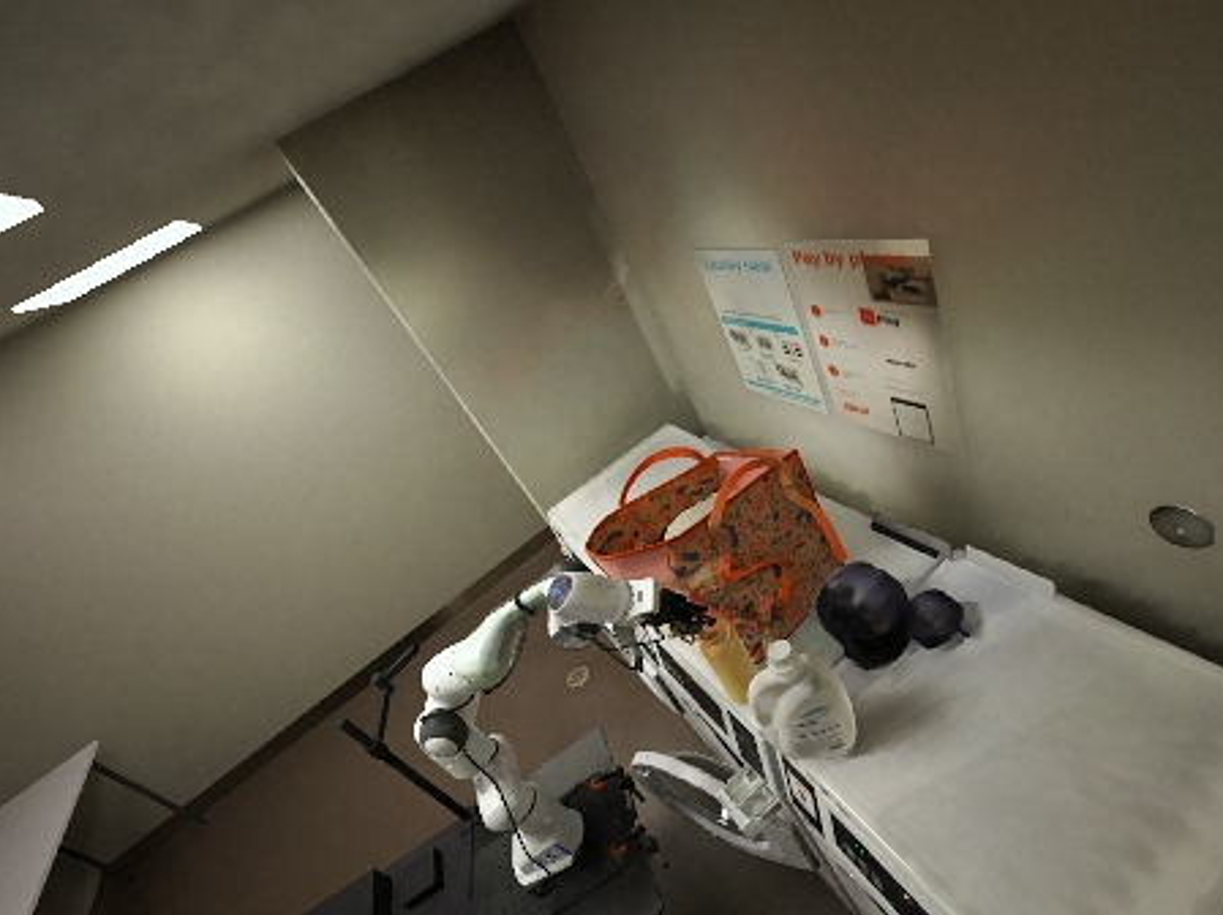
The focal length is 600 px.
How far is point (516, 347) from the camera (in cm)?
227.0
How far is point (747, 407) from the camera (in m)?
2.325
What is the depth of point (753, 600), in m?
1.442
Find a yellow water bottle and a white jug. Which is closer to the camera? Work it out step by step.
Yellow water bottle: at (723, 663), depth ≈ 128.8 cm
White jug: at (821, 701), depth ≈ 111.0 cm
Depths: 111.0 < 128.8
Closer: white jug
